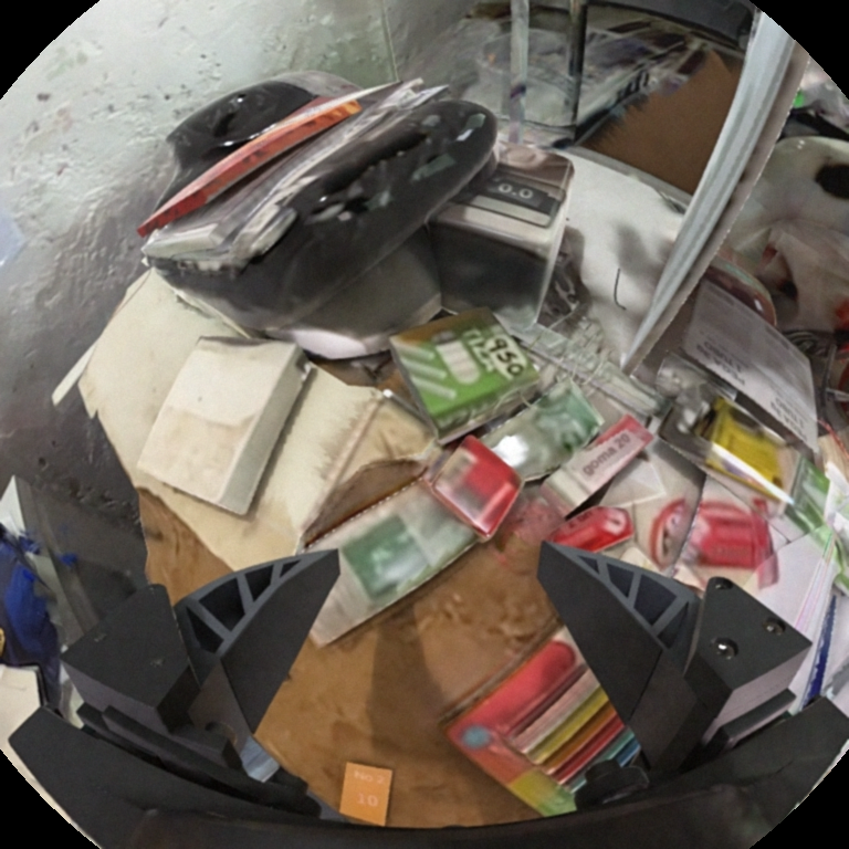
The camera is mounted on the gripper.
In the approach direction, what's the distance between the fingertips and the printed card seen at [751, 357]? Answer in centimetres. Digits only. 6.9
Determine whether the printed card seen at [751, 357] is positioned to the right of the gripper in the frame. yes
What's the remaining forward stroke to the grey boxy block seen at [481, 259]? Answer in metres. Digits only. 0.092
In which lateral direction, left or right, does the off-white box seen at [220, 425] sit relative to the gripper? left
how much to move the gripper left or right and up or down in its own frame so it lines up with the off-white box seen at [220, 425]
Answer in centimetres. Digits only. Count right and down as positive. -12.3, -3.8
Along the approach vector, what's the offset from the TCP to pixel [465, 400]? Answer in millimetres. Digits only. 83
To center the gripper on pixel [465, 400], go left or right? right
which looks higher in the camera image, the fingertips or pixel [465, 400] pixel [465, 400]
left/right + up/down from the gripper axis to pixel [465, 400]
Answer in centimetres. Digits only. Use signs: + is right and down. 1.7, -5.0
